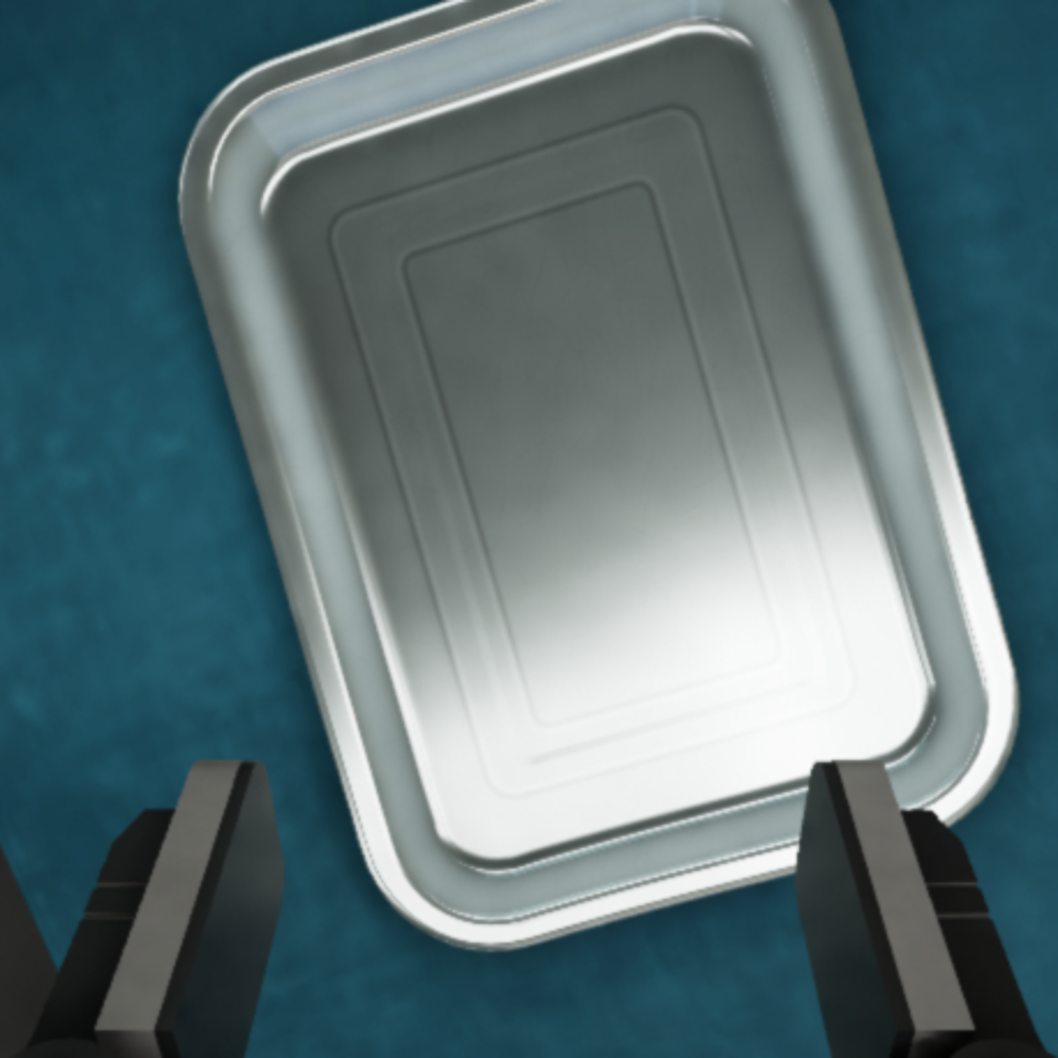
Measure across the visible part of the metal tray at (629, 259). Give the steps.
Real size ≈ 19.0 cm
Edges: (268, 533), (928, 352)
Apparent size = √((928 − 268)² + (533 − 352)²) = 684 px
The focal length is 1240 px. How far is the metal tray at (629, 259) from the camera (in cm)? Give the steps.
Depth = focal length × real size / apparent size = 1240 × 19.0 / 684 = 34.4 cm
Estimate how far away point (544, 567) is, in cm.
36.4
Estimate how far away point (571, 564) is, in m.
0.363
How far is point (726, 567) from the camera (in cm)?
36.0
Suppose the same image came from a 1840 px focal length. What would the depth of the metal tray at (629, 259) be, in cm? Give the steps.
Depth = focal length × real size / apparent size = 1840 × 19.0 / 684 = 51.1 cm
